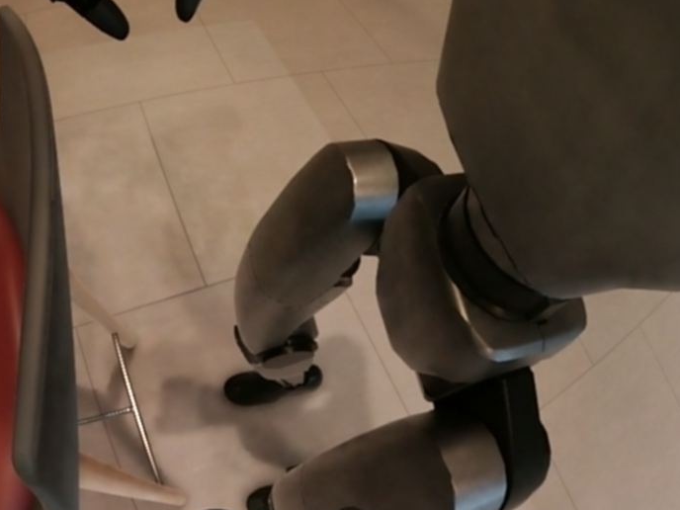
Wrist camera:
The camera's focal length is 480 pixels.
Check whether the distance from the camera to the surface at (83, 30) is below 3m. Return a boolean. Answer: True
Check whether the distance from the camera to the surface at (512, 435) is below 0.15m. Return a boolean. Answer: False
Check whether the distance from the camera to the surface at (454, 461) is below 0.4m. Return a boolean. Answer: True
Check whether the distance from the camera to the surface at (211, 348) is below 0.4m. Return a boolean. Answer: False
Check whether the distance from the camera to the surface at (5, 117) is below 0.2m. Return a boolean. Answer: False
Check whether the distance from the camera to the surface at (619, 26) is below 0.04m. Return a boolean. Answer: False
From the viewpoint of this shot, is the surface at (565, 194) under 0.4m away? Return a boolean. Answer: True
